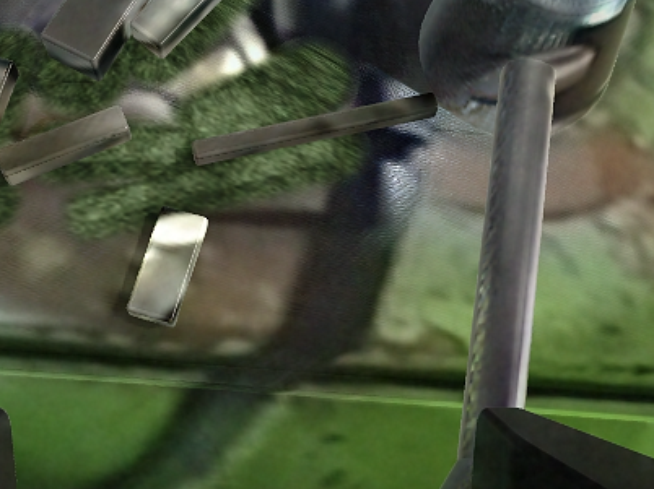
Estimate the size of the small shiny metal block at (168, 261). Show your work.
True size: about 3.3 cm
Opposite edges: (149, 319), (185, 211)
Size in the image = sqrt((185 - 149)^2 + (319 - 211)^2) = 114 px
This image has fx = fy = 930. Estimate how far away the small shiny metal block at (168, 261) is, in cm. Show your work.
Distance from the camera = focal length * true size / size in the image = 930 * 3.3 / 114 = 26.9 cm
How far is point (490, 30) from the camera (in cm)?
24.4
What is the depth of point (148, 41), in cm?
27.8
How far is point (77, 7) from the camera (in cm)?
27.5
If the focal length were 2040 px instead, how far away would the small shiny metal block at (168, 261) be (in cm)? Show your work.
Distance from the camera = focal length * true size / size in the image = 2040 * 3.3 / 114 = 59.1 cm
